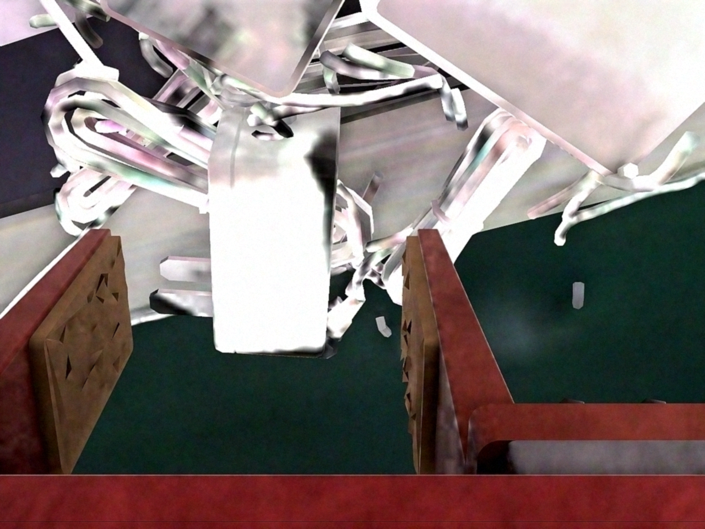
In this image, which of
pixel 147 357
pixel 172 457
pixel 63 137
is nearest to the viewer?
pixel 63 137

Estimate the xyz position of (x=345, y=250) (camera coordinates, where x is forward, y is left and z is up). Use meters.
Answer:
(0.178, 0.001, 0.003)

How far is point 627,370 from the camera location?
0.24m

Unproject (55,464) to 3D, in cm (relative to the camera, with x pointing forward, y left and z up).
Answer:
(11.3, 4.1, -2.7)

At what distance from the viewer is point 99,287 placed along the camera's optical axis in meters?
0.13

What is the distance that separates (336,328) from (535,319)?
57mm

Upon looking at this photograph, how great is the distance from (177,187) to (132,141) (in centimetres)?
1.4

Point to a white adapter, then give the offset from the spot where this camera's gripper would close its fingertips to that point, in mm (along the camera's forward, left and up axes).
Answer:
(253, 237), offset (21, 5, 10)

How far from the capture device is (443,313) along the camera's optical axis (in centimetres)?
11.3

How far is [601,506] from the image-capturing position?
6.2cm

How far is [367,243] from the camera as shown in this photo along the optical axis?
0.18 metres

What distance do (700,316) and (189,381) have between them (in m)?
0.15

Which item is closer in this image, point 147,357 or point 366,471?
point 147,357

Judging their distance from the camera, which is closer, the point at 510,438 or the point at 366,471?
the point at 510,438

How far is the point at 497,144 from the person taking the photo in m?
0.15

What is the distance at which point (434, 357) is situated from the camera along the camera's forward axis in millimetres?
107

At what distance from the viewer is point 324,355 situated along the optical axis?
216 millimetres

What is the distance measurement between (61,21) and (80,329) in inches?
2.86
